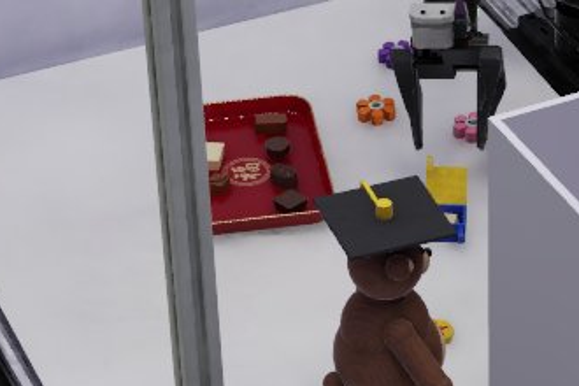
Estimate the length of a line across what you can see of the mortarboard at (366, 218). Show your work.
Actual size ≈ 10.6 cm
Endpoints: (328, 227), (436, 202)
Apparent size = √((436 − 328)² + (227 − 202)²) = 111 px
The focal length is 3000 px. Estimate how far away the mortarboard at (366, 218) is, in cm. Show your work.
Depth = focal length × actual size / apparent size = 3000 × 10.6 / 111 = 286.5 cm
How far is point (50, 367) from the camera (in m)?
3.04
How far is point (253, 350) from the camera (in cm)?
303.9
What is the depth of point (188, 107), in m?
2.09
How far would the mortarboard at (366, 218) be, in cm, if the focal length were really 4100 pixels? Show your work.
Depth = focal length × actual size / apparent size = 4100 × 10.6 / 111 = 391.5 cm
